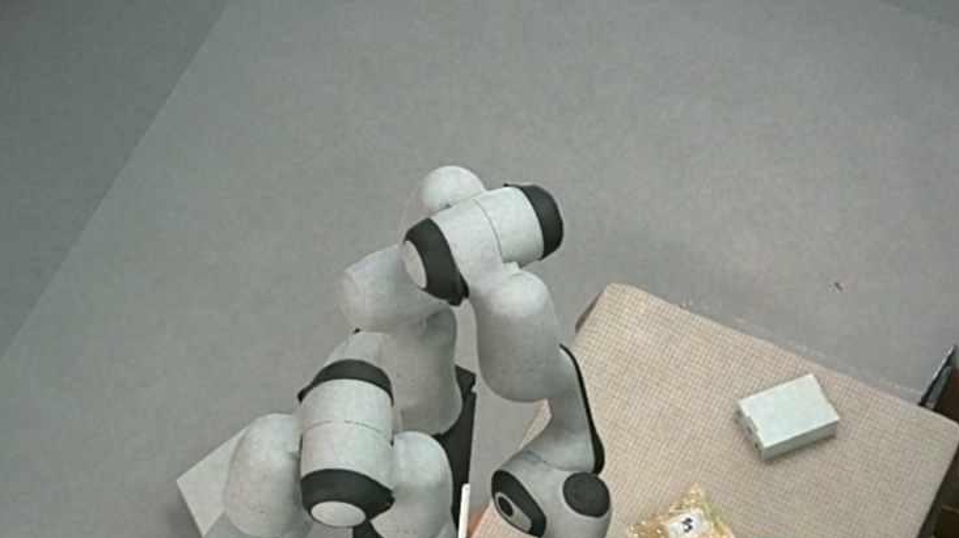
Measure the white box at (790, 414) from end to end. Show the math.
True size: about 13.9 cm
Endpoints: (744, 432), (827, 401)
Size in the image = sqrt((827 - 744)^2 + (432 - 401)^2) = 89 px
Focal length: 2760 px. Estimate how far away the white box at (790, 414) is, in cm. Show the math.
Distance = focal length * true size / size in the image = 2760 * 13.9 / 89 = 431.1 cm
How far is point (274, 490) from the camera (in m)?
3.48
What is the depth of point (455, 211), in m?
3.61
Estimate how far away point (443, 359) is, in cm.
407.6
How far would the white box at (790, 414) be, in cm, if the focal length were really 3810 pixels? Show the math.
Distance = focal length * true size / size in the image = 3810 * 13.9 / 89 = 595.0 cm
